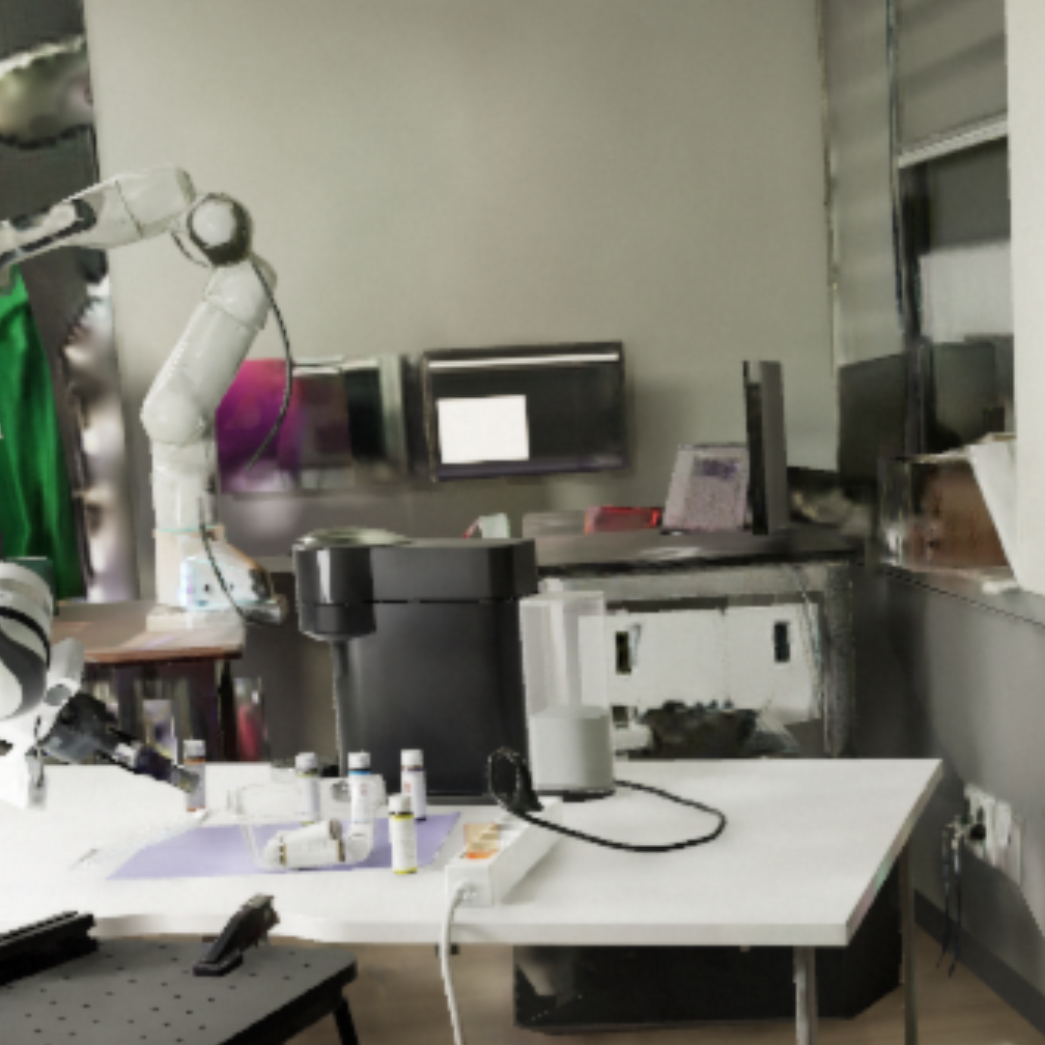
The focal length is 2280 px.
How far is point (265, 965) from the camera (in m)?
1.794
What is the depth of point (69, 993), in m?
1.746
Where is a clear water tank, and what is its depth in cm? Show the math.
Location: (589, 757)
Opposite edges: (561, 591), (573, 789)
Span in the image = √((573 - 561)² + (789 - 591)²) = 198 px
Actual span ≈ 22.4 cm
Depth = focal length · actual span / span in the image = 2280 · 22.4 / 198 = 257.9 cm
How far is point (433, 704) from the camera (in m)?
2.593
